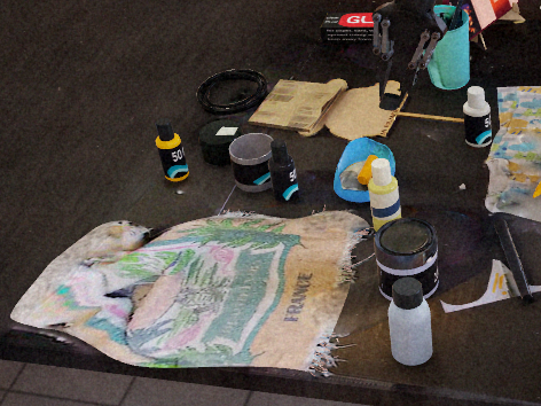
Relative to the camera, the wooden sign at pixel (x=353, y=122) is deeper than the printed tea towel at pixel (x=191, y=278) by 23 centimetres.
Of the spot at (x=37, y=40) and the small bottle at pixel (x=478, y=119), the more distant from the viewpoint is the spot at (x=37, y=40).
The distance of the spot at (x=298, y=92) from the small bottle at pixel (x=478, y=119) is about 31 centimetres.
Between the spot at (x=359, y=234) and the spot at (x=305, y=100), the one closer to the camera is the spot at (x=359, y=234).
The camera is separated from the spot at (x=89, y=232) by 158 centimetres.
